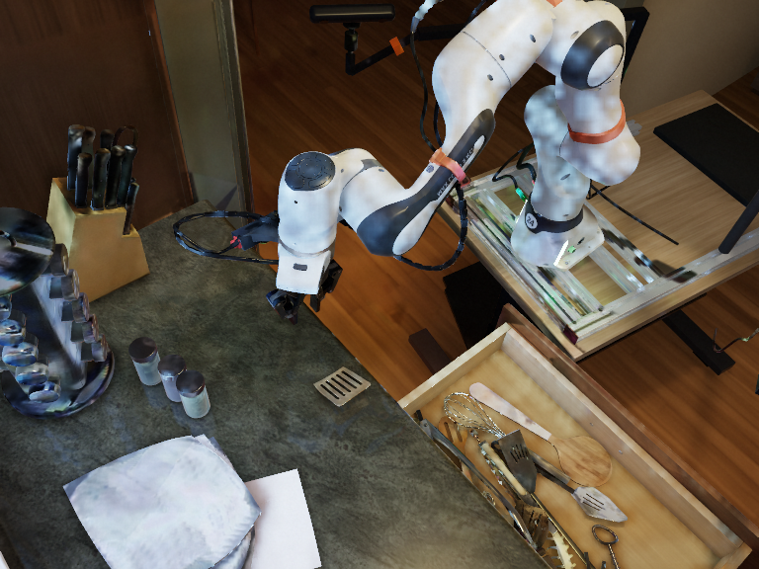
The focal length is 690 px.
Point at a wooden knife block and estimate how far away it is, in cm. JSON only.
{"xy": [75, 208], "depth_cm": 115.1}
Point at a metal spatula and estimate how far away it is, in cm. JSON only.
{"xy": [529, 469], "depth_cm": 130.6}
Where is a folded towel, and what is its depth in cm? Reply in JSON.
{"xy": [197, 505], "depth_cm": 105.3}
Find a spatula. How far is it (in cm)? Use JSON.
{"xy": [586, 458], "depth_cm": 134.3}
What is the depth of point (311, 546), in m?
1.054
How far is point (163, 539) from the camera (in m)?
1.011
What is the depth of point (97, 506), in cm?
103.9
